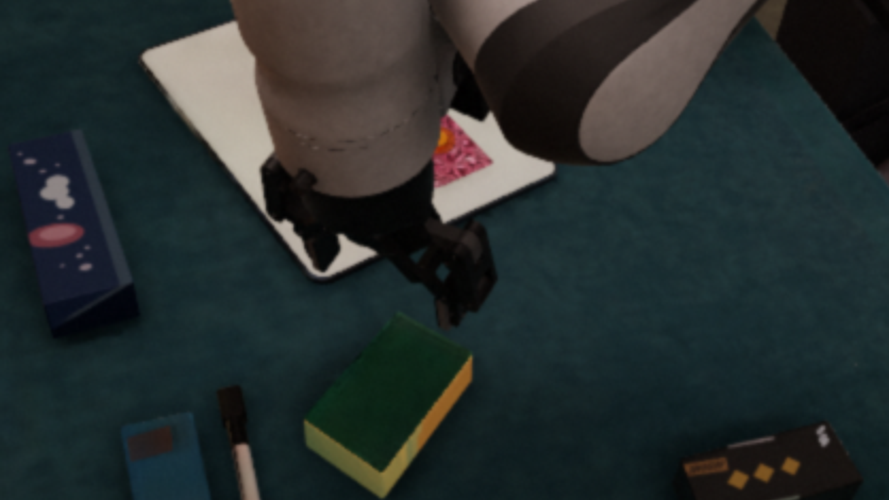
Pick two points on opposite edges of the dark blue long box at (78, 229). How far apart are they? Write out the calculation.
Real size ≈ 5.5 cm
Edges: (30, 242), (112, 221)
Apparent size = √((112 − 30)² + (242 − 221)²) = 85 px
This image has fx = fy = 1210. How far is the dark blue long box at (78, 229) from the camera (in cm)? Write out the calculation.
Depth = focal length × real size / apparent size = 1210 × 5.5 / 85 = 78.3 cm
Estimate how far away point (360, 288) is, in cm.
87.5
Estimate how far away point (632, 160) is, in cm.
99.3
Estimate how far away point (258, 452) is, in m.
0.78
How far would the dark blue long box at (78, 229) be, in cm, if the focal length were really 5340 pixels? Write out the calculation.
Depth = focal length × real size / apparent size = 5340 × 5.5 / 85 = 345.5 cm
